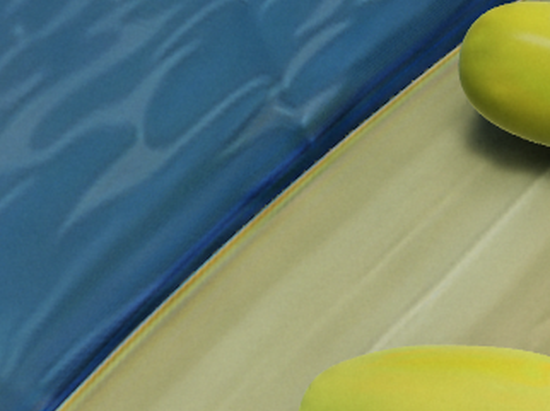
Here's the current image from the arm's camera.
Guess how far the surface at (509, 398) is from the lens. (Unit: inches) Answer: Approx. 5.2in.
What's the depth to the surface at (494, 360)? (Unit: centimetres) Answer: Approx. 14.8cm.
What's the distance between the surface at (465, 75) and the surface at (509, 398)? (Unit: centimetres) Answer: Approx. 16.4cm.
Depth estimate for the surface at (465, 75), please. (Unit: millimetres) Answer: Approx. 255mm.
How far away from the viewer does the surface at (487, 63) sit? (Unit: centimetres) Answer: Approx. 24.0cm.
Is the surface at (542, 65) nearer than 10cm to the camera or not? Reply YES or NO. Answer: NO.
